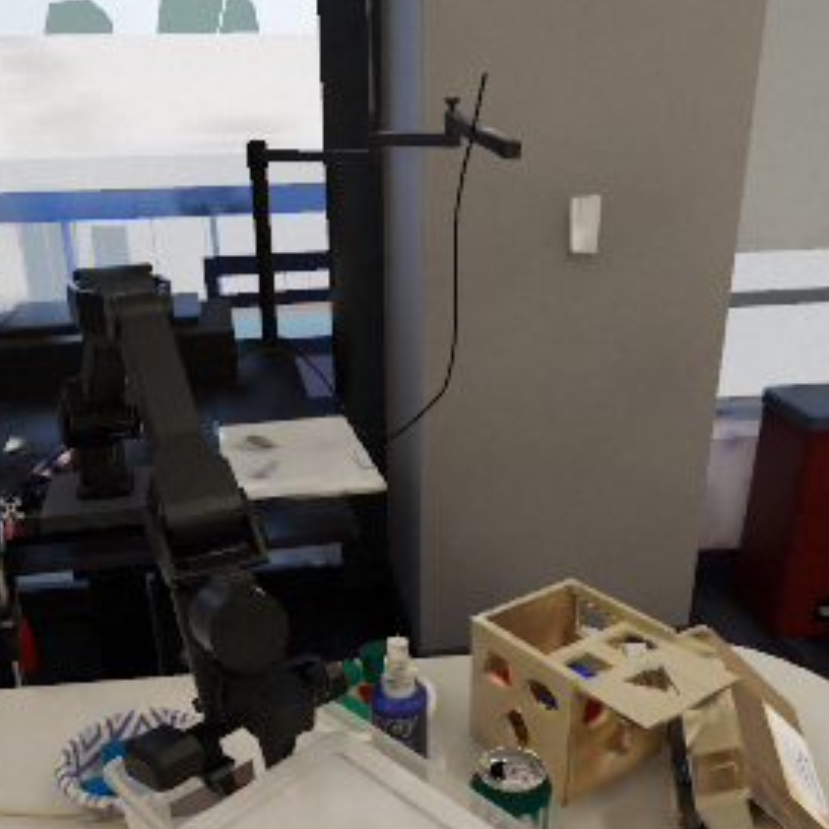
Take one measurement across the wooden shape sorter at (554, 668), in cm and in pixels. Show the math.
True size ~ 22.8 cm
Edge pixels: (480, 612), (661, 750)
Size in pixels = sqrt((661 - 480)**2 + (750 - 612)**2) = 228 px
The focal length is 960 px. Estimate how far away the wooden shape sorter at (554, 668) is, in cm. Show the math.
Depth = focal length * true size / size in pixels = 960 * 22.8 / 228 = 96.0 cm
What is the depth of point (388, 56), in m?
2.208
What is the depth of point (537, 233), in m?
2.006
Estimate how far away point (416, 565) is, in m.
2.339
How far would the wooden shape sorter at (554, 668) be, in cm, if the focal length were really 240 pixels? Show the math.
Depth = focal length * true size / size in pixels = 240 * 22.8 / 228 = 24.0 cm
